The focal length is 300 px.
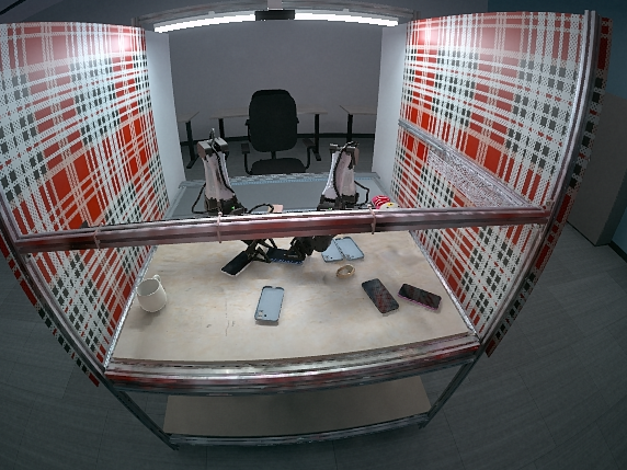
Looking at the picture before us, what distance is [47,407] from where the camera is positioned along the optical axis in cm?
107.6

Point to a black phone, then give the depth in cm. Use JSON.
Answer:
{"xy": [421, 299], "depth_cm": 94.7}

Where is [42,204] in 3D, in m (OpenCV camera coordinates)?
(-0.671, -0.080, 0.532)

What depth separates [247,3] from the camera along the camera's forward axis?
3.371 feet

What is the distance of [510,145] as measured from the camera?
0.70 meters

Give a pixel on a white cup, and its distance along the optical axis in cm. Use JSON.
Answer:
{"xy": [155, 297], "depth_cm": 85.0}

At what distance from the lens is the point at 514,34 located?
568 mm

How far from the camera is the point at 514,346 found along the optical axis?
1593mm

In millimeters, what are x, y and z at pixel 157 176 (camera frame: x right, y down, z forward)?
(-786, -296, 1364)

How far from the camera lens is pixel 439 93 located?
1.04 m

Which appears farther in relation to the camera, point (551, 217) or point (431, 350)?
point (431, 350)

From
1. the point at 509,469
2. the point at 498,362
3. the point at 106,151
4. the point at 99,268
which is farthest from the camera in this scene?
the point at 498,362

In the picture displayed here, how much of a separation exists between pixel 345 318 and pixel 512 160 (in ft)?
2.23

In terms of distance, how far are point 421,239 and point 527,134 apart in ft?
2.49

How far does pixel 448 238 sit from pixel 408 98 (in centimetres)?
71.2

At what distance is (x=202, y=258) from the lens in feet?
3.70

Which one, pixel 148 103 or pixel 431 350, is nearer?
pixel 431 350

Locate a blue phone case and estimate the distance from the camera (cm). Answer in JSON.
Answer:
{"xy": [268, 299], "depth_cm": 95.1}

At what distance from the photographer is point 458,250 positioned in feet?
3.35

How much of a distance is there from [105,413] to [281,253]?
4.413 ft
